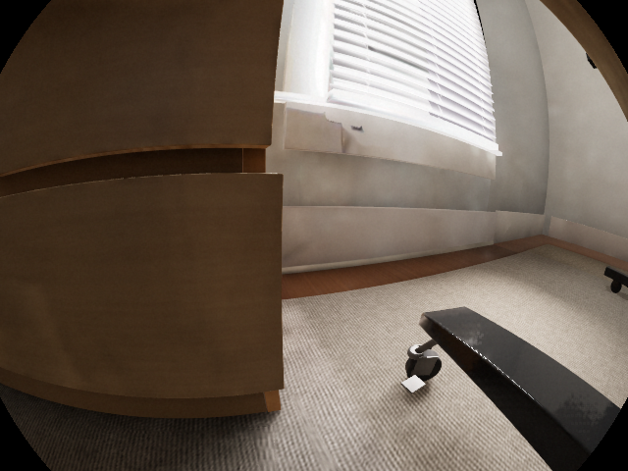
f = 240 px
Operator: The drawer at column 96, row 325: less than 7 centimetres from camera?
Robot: no
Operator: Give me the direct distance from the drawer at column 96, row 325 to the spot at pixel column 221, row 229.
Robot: 14.3 centimetres
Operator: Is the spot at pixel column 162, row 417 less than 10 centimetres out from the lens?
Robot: no
